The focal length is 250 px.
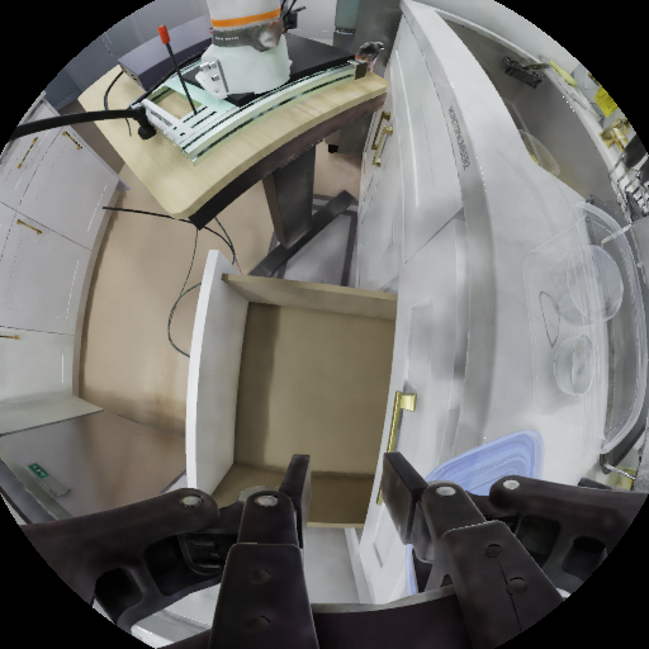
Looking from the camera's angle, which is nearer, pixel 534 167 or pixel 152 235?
pixel 534 167

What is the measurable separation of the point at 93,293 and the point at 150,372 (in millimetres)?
645

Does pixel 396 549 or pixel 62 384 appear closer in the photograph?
pixel 396 549

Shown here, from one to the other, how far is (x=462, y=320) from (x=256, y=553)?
227 millimetres

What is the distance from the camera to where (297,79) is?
1.082ft

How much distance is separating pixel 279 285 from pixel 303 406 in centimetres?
32.5

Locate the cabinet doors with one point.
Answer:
(384, 245)

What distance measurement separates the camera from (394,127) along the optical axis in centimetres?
45.4

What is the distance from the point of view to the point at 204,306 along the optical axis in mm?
374

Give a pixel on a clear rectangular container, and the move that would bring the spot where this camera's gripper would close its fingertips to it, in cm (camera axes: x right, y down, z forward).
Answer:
(573,370), offset (13.7, -3.5, 0.2)

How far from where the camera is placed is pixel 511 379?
0.135 m

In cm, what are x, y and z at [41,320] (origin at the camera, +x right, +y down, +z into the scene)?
(-129.8, -2.0, 62.4)

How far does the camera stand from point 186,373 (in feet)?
3.328

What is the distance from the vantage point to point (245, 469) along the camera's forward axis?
0.555 metres

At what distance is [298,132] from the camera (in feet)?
1.243

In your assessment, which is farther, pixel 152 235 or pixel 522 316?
pixel 152 235

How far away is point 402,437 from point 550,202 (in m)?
0.326

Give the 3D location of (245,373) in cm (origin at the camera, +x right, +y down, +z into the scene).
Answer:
(-19.9, 12.2, 60.4)

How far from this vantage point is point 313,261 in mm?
1085
